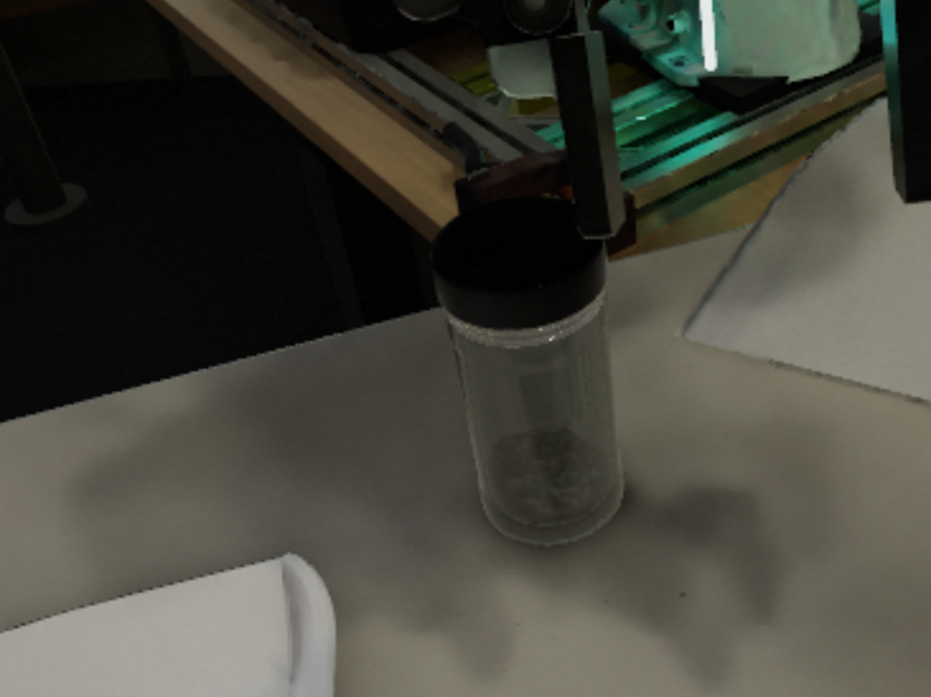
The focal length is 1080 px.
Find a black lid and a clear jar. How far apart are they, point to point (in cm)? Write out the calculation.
Black lid: pixel (553, 265), depth ~ 29.4 cm
Clear jar: pixel (571, 433), depth ~ 32.1 cm
Offset in the image plane ~ 4.9 cm
Depth offset = 32.1 - 29.4 = 2.7 cm
Straight-line distance = sqrt(offset in the image plane**2 + depth offset**2) = sqrt(4.9**2 + 2.7**2) = 5.6 cm
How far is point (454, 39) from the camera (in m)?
1.035
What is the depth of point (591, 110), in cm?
19.6
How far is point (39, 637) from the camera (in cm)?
31.9
